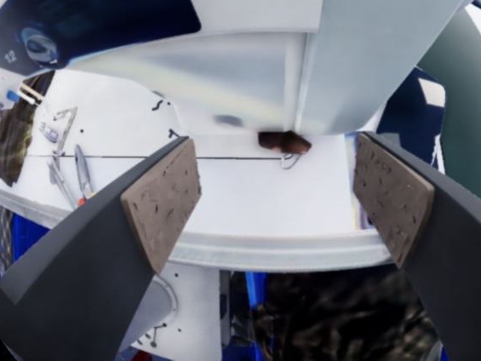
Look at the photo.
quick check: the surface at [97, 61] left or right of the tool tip That's left.
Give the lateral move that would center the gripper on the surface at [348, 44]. 4 centimeters right, more or less.
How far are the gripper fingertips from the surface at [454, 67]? Around 37 centimeters, I'd say.
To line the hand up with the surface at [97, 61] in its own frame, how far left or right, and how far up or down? Shift 11 centimeters left and 5 centimeters up.
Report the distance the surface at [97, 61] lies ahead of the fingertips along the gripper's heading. Roughly 4 centimeters.
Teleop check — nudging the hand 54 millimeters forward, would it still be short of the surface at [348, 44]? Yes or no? no
